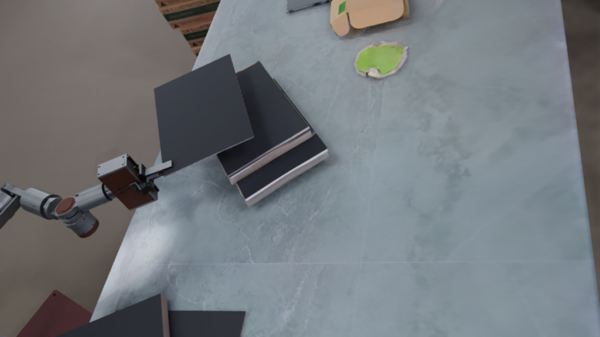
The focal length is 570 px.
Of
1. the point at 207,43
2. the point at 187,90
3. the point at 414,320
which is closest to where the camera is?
the point at 414,320

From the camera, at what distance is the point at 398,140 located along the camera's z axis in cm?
153.0

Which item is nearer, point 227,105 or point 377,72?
point 227,105

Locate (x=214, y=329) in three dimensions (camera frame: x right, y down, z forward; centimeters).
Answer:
(-20.3, 38.5, 136.1)

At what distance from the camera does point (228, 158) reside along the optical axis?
1549mm

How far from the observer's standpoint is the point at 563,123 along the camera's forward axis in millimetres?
1384

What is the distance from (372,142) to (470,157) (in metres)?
0.27

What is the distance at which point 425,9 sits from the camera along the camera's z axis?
1.82 meters

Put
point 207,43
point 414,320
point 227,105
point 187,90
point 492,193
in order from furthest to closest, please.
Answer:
1. point 207,43
2. point 187,90
3. point 227,105
4. point 492,193
5. point 414,320

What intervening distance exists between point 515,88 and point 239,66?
0.92m

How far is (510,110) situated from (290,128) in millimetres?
572

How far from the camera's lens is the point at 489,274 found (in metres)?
1.22

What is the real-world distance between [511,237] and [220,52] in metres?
1.25

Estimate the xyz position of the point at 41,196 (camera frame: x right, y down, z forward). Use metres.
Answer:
(-0.717, 0.077, 1.583)

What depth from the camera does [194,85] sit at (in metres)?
1.65

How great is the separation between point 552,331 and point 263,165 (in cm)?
80.0

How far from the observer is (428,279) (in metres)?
1.26

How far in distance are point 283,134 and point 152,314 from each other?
1.862 ft

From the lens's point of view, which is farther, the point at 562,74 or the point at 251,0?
the point at 251,0

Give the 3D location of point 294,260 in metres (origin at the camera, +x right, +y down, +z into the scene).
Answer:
(-0.014, 0.227, 1.410)

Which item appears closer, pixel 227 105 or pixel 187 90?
pixel 227 105

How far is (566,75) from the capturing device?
1.47 metres

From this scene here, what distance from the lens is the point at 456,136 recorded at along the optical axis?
4.825 feet
